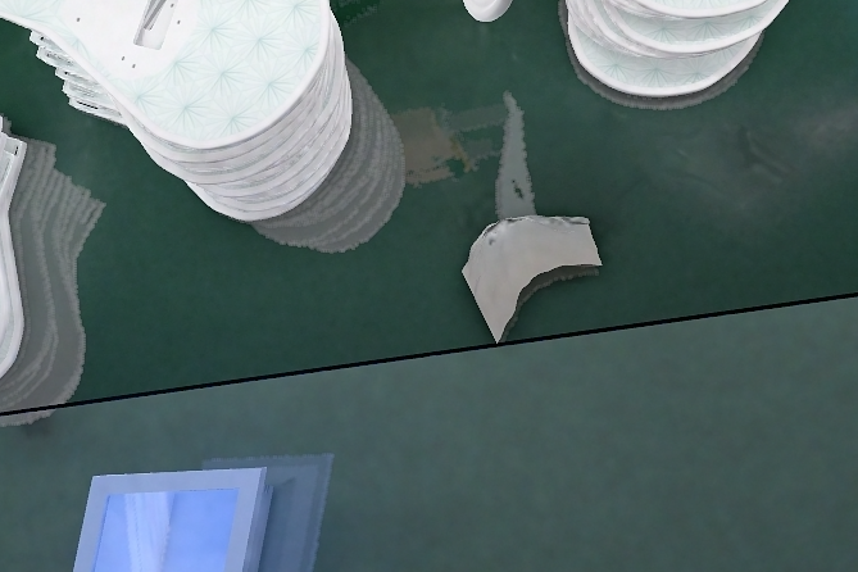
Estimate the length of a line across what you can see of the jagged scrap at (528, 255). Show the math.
Real size ~ 12.2 cm
Opposite edges: (474, 297), (582, 216)
Apparent size = sqrt((582 - 474)**2 + (297 - 216)**2) = 135 px
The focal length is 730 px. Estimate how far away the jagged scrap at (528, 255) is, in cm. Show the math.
Depth = focal length * real size / apparent size = 730 * 12.2 / 135 = 66.0 cm
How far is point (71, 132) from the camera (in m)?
0.695
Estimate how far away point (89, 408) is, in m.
0.671
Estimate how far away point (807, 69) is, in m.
0.651
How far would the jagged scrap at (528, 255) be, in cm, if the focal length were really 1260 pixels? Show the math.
Depth = focal length * real size / apparent size = 1260 * 12.2 / 135 = 113.9 cm
